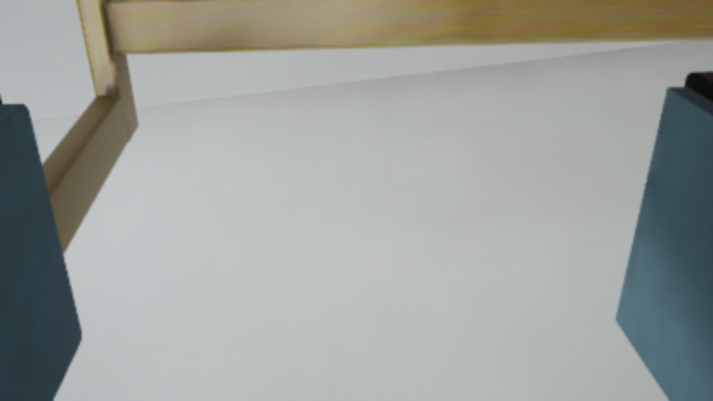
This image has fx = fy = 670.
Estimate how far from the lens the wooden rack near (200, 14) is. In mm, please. About 232 mm.
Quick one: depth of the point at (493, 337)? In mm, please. About 494 mm.
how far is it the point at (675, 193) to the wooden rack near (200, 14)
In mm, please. About 197 mm.
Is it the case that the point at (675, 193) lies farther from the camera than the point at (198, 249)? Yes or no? No.
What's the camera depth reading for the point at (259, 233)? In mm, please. About 546 mm.
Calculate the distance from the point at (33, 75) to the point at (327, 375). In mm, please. About 330 mm.
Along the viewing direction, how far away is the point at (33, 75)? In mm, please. About 523 mm.
